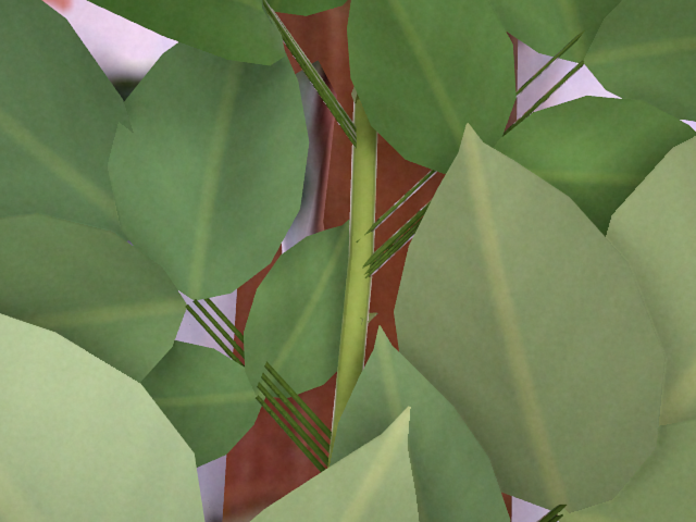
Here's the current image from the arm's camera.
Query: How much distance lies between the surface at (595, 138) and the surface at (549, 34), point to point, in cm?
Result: 2 cm
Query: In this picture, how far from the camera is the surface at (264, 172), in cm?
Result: 6 cm
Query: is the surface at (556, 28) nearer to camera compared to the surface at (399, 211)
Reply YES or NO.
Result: YES
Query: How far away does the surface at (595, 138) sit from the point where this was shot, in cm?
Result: 7 cm
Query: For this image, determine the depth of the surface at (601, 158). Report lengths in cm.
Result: 7 cm
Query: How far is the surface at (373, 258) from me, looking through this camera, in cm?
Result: 7 cm
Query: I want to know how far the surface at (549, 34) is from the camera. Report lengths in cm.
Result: 7 cm
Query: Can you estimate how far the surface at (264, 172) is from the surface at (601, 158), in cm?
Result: 5 cm
